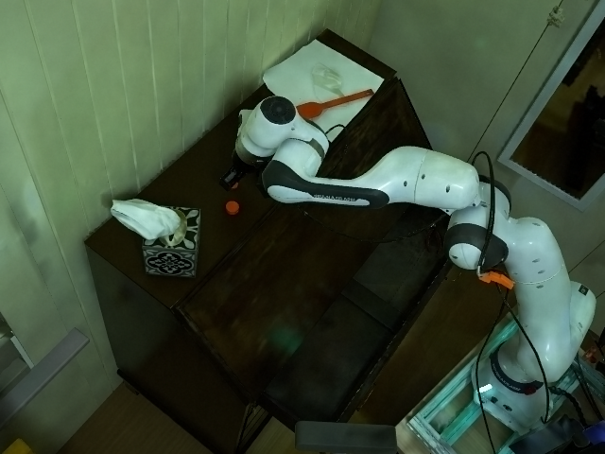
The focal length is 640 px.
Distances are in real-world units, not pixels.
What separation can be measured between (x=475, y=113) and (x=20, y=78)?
5.879 ft

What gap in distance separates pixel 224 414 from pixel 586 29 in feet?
5.003

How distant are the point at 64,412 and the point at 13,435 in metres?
0.242

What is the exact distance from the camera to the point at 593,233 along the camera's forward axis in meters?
2.415

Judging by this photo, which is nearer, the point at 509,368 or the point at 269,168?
the point at 269,168

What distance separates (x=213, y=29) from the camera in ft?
4.773

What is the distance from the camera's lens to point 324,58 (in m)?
1.896

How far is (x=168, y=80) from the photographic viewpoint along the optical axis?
142.0 centimetres

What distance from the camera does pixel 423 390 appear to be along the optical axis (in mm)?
2524

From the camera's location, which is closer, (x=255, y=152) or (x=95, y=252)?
(x=255, y=152)

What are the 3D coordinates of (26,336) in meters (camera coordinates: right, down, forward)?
(-0.668, 0.265, 1.541)

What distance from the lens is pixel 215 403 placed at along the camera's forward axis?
1735mm

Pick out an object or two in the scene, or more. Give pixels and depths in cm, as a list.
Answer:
- dark brown wooden panel [246, 291]: 154.5 cm
- translucent crumpled sheet [323, 76]: 185.1 cm
- white paper [282, 78]: 182.8 cm
- white tissue [155, 226]: 133.8 cm
- patterned tissue box [160, 259]: 139.0 cm
- red spatula [310, 108]: 177.2 cm

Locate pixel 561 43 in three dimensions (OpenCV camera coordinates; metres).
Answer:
(0.816, -0.575, 2.000)

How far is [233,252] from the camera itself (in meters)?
1.522

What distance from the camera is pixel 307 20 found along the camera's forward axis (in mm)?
1882

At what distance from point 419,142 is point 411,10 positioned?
2.015 feet

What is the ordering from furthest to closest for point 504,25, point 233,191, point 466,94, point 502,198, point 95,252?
point 466,94 > point 504,25 > point 233,191 > point 95,252 > point 502,198
